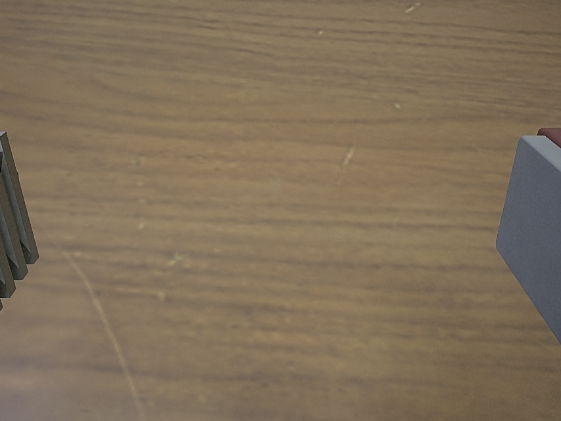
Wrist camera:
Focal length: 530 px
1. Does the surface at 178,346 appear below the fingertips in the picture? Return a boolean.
True.
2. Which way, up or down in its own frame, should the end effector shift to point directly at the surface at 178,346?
The gripper should go down.
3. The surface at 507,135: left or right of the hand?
Going by the photo, right.
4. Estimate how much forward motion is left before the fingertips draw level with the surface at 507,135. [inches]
The surface at 507,135 is 4.3 inches ahead.
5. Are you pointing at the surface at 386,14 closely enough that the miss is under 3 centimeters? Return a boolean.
false
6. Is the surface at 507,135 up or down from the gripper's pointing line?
It's down in the gripper's frame.
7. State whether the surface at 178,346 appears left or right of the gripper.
Going by the photo, left.
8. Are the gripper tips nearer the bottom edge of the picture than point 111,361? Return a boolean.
False.
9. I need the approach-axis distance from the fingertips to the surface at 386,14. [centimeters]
16.0 centimeters from the fingertips.
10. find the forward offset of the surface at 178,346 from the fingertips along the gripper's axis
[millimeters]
40 millimeters from the fingertips.
